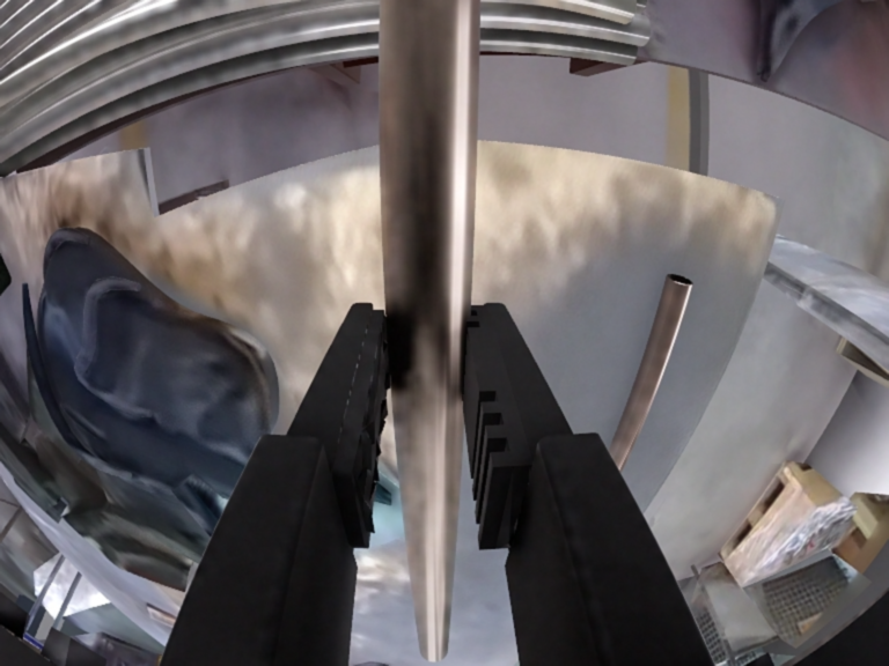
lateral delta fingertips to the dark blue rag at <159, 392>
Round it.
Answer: Maybe 14 cm left.
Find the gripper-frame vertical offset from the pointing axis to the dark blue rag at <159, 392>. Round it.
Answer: The up/down move of the end effector in its own frame that lines it up with the dark blue rag at <159, 392> is 7 cm down.
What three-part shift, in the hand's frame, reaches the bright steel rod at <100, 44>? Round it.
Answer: 13 cm left, 9 cm up and 7 cm forward to get there.
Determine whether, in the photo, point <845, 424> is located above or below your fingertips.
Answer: In the photo, point <845, 424> is below the fingertips.
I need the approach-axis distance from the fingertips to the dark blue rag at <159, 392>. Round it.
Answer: It's 7 cm.
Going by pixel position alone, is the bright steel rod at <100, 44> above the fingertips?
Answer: Yes.
